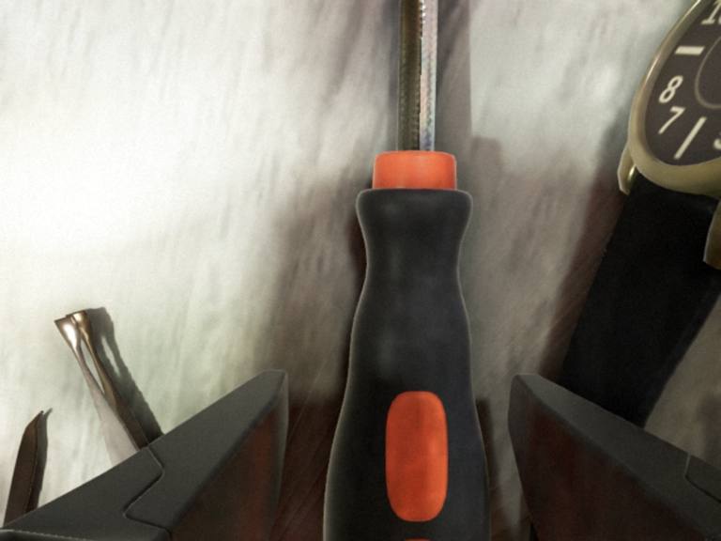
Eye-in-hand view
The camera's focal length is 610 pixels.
Measure how far the metal tweezers seen at (115,431) and the spot at (700,248) are from each other. A rough figure will do. Don't use digits. four inches
How far off is the metal tweezers seen at (115,431) from whoever took this picture? A rough figure will do. Don't use digits. five inches
Depth estimate for the spot at (600,212), please. A rough figure will do. Don't use digits. five inches
What is the distance between the spot at (639,477) and the spot at (516,66), measured point to point? A rough figure will do. Don't use digits. three inches
From the camera, how far is the spot at (516,66)? A rough figure will do. Don't use digits. five inches
